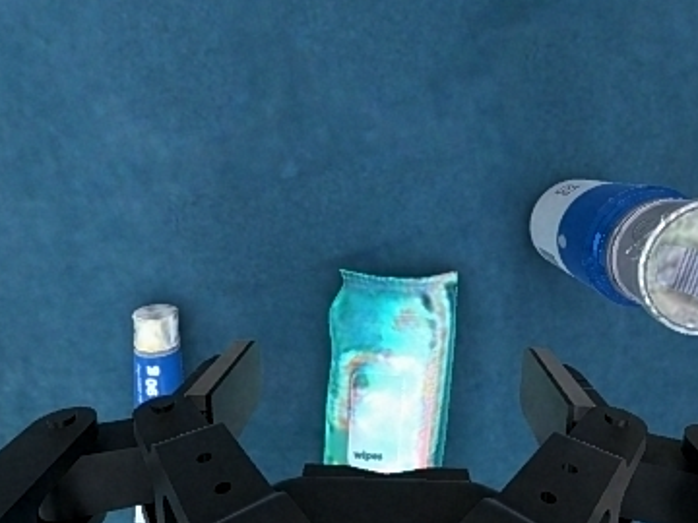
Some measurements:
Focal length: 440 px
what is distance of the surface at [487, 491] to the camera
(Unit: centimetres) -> Approximately 7.6cm
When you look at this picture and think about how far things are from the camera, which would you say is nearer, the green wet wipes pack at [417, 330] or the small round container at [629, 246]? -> The small round container
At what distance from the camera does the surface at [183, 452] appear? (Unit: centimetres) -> Approximately 8.0cm
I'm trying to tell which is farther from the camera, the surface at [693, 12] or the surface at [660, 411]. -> The surface at [660, 411]
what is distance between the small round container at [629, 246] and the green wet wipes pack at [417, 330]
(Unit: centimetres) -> Approximately 15.3cm
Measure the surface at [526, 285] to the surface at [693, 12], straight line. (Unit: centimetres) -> Approximately 22.2cm
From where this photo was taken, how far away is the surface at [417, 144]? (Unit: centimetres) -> Approximately 31.7cm
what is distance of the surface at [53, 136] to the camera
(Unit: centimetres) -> Approximately 34.7cm
